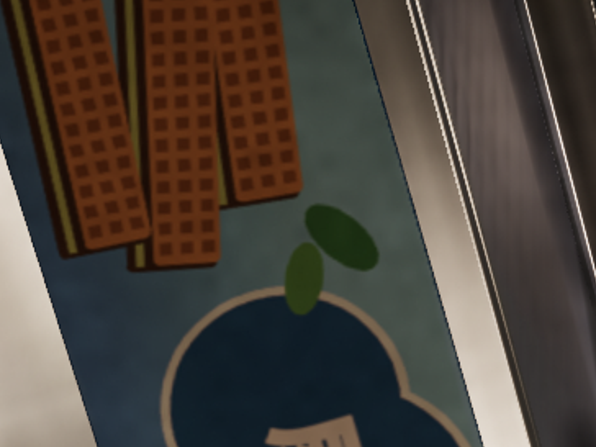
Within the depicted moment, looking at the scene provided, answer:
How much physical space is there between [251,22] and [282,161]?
19 mm

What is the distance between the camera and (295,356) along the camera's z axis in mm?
167

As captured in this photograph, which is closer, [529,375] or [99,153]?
[99,153]

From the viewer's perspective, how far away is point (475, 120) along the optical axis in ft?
0.67

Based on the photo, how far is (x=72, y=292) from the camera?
0.535ft

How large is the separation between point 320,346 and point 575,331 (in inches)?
2.27

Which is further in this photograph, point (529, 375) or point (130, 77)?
point (529, 375)

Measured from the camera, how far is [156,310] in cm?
16.4

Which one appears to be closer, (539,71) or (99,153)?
(99,153)

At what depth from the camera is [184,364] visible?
0.544 ft

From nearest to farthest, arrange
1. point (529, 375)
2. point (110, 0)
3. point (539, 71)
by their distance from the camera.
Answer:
point (110, 0)
point (539, 71)
point (529, 375)

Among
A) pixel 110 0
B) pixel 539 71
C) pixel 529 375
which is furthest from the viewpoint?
pixel 529 375

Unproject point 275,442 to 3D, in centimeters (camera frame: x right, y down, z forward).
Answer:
(-0.3, 3.1, 16.9)

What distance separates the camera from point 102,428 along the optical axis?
0.17m

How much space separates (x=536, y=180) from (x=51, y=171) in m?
0.08

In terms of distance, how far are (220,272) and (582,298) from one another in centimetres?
6.9

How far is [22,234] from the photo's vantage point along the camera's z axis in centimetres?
20.7

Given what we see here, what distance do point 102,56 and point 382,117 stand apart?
0.04m

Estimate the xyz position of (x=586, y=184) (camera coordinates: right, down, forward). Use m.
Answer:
(0.046, -0.006, 0.196)

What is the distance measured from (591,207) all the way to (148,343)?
0.08m

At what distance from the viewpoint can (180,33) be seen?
0.16m

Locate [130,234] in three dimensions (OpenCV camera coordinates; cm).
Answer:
(-2.3, 0.2, 16.2)

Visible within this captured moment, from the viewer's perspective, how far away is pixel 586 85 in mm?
193
